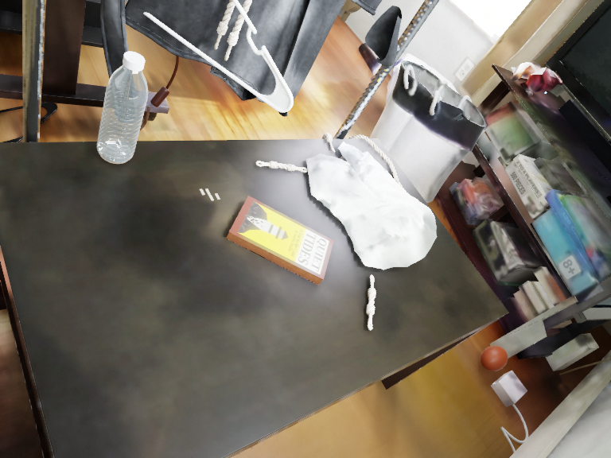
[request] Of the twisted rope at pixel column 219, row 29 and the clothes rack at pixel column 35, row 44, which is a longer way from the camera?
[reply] The twisted rope.
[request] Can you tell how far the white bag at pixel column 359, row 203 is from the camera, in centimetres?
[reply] 95.0cm.
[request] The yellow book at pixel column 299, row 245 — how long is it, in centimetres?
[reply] 18.8cm.
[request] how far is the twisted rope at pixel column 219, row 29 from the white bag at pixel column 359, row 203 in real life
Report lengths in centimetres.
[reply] 43.3cm.
